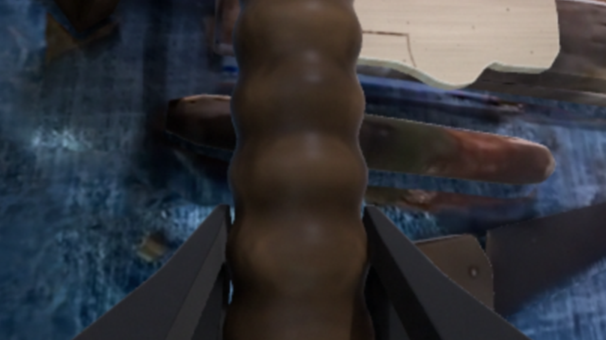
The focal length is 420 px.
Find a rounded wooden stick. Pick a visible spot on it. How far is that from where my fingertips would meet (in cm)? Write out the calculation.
Where the fingertips would meet: at (296, 222), depth: about 11.1 cm
Rounded wooden stick: at (481, 154), depth: about 32.1 cm
Forward = object depth - fingertip depth = 32.1 - 11.1 = 21.0 cm
Right of the fingertips: about 15.8 cm
Down from the fingertips: about -1.6 cm
Total distance = sqrt(forward^2 + right^2 + down^2) = sqrt(21.0^2 + 15.8^2 + (-1.6)^2) = 26.3 cm
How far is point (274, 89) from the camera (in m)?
0.093
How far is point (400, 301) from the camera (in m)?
0.075
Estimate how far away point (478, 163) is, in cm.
32.1
